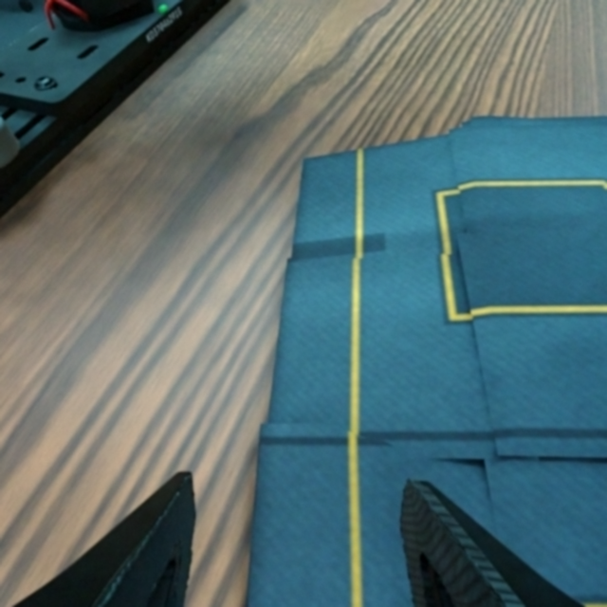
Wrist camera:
> Judge whether the point at 505,95 lies more than 60 centimeters away from the camera. (Y/N)
N
> the point at 58,322 further than 9 centimeters from cam
(Y/N)
Y
> Is the point at 101,512 at a shallower depth than the point at 222,248? (Y/N)
Y
> Give the depth of the point at 433,505 relative to the camera.
7.4 centimeters
> Does the point at 514,220 lie beyond 7.2 centimeters of the camera? (Y/N)
Y
> The point at 505,95 from the point at 58,322, distance?
26.1 centimeters
> Camera distance of the point at 391,256?
17.5 centimeters
